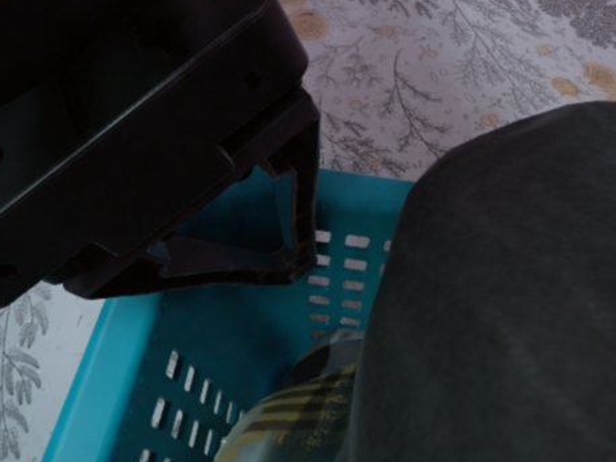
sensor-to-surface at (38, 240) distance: 7.0 centimeters
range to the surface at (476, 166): 10.2 centimeters
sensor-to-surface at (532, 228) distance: 7.5 centimeters
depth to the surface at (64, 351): 23.0 centimeters
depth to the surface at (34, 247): 7.1 centimeters
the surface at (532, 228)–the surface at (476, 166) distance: 3.1 centimeters
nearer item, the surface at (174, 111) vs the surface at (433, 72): the surface at (174, 111)
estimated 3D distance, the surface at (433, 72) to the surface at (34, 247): 33.8 centimeters
